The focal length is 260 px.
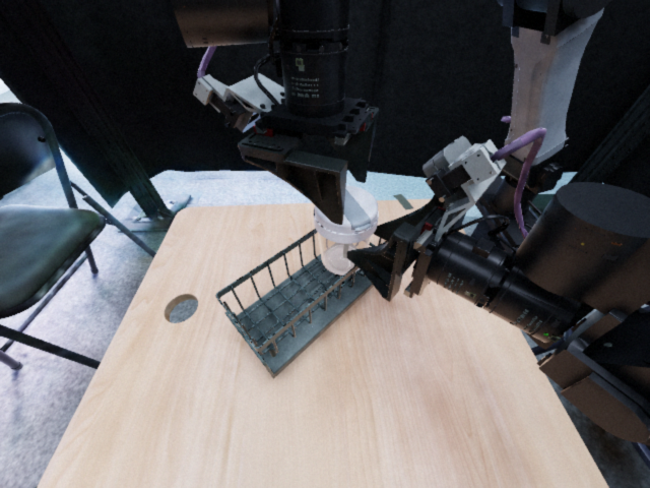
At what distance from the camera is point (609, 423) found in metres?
0.16

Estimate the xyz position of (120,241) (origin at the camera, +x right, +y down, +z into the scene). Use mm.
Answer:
(-1060, -13, 1329)

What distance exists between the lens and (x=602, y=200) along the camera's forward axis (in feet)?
0.53

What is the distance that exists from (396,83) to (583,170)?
3.401ft

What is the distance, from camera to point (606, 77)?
3.478ft

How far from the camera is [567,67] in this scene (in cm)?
29.2

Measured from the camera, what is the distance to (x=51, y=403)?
33.39 inches

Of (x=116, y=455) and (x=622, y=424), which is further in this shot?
(x=116, y=455)

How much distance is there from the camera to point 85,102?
97.7 centimetres

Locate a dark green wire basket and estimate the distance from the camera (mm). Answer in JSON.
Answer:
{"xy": [325, 297], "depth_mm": 321}

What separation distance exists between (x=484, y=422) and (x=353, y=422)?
0.509 feet

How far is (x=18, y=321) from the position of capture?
40.93 inches

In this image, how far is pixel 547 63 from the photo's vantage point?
28.0cm

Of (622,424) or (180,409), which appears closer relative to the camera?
(622,424)

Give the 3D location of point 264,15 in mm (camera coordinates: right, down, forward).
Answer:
(-41, -154, 174)

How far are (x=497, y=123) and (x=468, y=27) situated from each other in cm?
41.7

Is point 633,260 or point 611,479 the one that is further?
point 611,479

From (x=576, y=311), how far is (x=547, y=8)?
0.906ft
